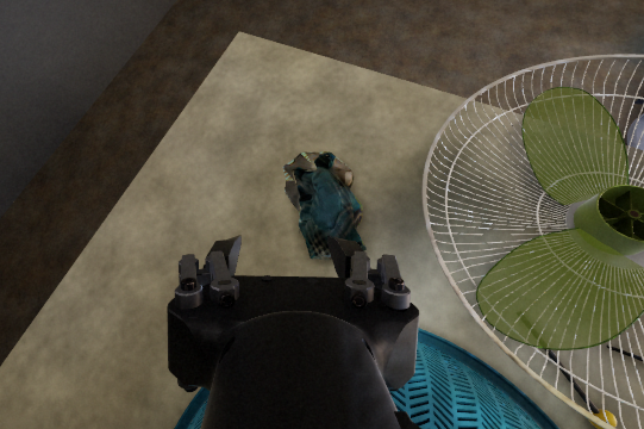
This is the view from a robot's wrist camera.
To be level with the teal checked rag, the gripper must still advance 8.1 inches.
In the end effector frame, the vertical misalignment between the approach axis and the green fan blade at (598,292) is 3.3 inches down.
To bring the tool in line with the teal checked rag, nudge it right.
In the end effector's own frame, reaching the point at (436,336) takes a move of 6.9 inches to the right, 5.9 inches down and 4.1 inches forward.
To be in line with the green fan blade at (598,292), the fingertips should slide 12.8 inches to the right.
